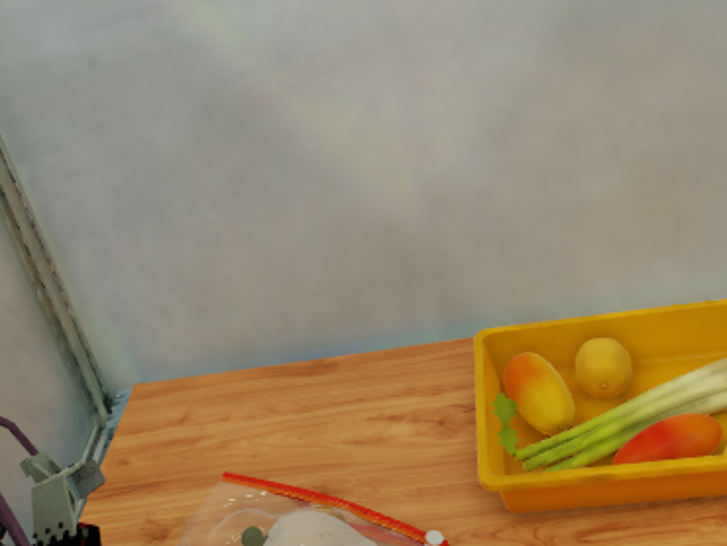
What's the as-the-crow-flies distance from the spot at (114,264) to the yellow fake fruit @ (592,362)? -> Close to 24 inches.
What's the as-the-crow-flies distance from the spot at (150,52) to the spot at (111,248)? -> Close to 11 inches.
What's the as-the-crow-flies distance from the spot at (521,450) to the spot at (234,228)? -> Close to 18 inches.
What's the as-the-crow-flies distance from the spot at (140,91) to the spot at (452,425)? -> Close to 21 inches.
Give me the depth of the yellow fake fruit @ (592,362). -> Maybe 43 inches.
The spot at (234,228) — depth? -> Estimated at 48 inches.
How much distance separates the camera from the spot at (111,248)? -> Roughly 49 inches.
